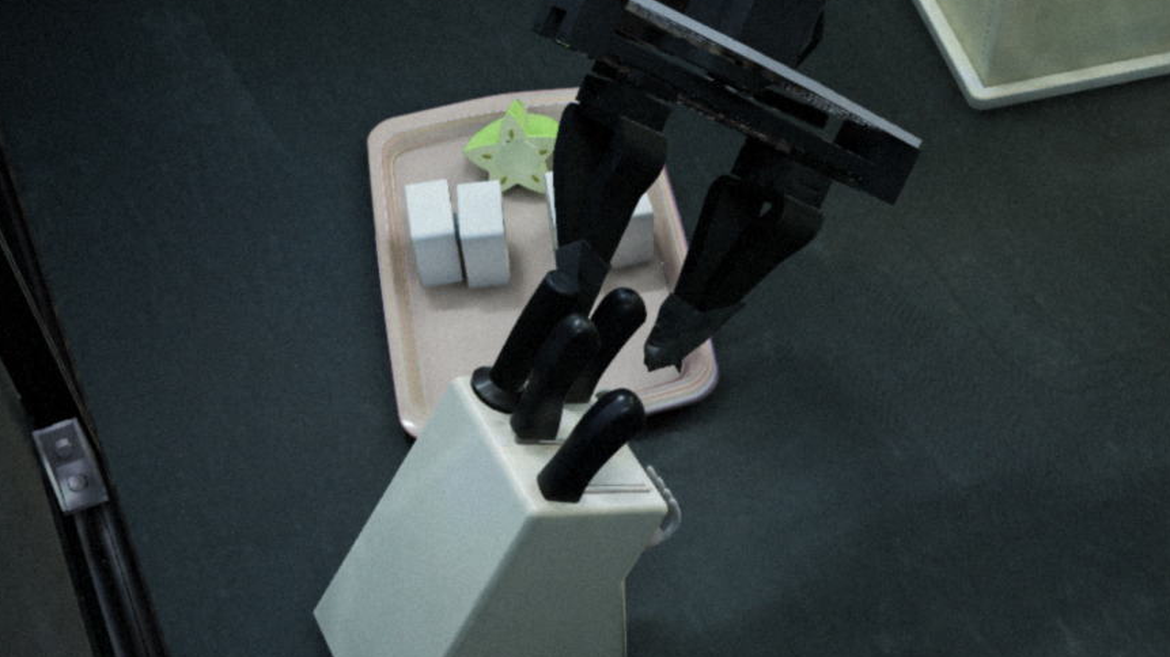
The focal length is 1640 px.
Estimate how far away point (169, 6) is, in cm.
96.3
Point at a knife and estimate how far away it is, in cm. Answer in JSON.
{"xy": [576, 463], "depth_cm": 55.7}
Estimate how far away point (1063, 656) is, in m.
0.669
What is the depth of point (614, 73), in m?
0.587
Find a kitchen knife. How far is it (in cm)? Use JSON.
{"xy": [582, 334], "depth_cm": 56.5}
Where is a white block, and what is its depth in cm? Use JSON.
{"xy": [474, 247], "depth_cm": 78.5}
